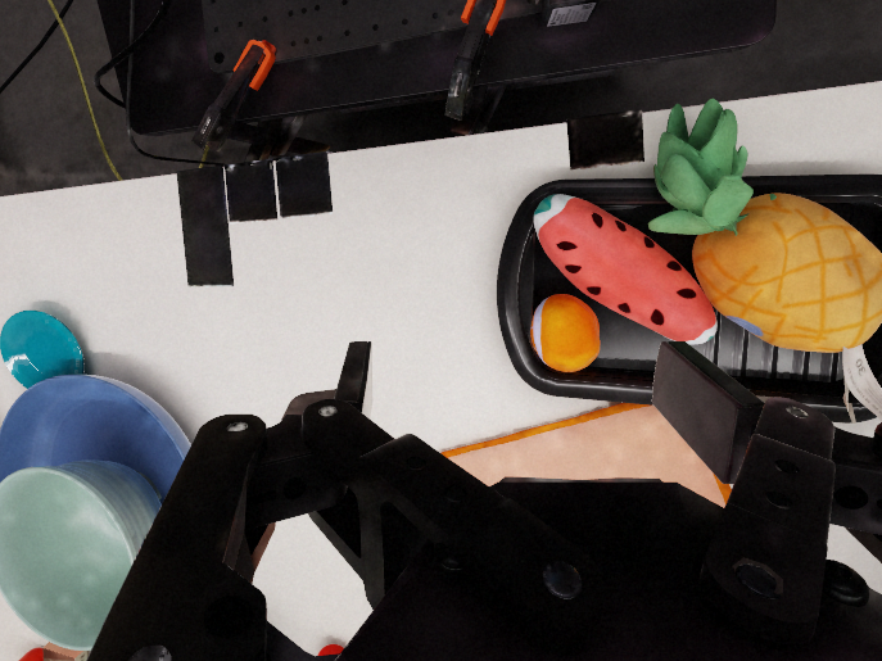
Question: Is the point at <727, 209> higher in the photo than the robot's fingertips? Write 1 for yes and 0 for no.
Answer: 1

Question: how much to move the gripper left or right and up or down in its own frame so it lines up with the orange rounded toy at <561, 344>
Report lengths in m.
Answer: right 0.071 m, then down 0.073 m

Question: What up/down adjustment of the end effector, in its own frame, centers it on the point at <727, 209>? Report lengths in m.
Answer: up 0.022 m

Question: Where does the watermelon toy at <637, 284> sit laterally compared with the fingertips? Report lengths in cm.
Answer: right 11.5 cm

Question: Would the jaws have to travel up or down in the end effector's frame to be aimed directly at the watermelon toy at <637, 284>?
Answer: down

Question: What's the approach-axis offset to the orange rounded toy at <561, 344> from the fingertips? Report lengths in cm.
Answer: 15.6 cm

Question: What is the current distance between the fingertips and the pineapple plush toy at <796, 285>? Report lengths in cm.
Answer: 20.6 cm

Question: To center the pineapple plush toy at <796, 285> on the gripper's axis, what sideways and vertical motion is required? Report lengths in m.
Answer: right 0.175 m, then down 0.013 m

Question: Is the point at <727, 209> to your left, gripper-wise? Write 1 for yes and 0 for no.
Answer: 0

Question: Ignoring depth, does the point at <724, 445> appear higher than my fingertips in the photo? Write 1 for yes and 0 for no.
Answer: 0

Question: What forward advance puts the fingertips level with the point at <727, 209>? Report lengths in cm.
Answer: 13.6 cm

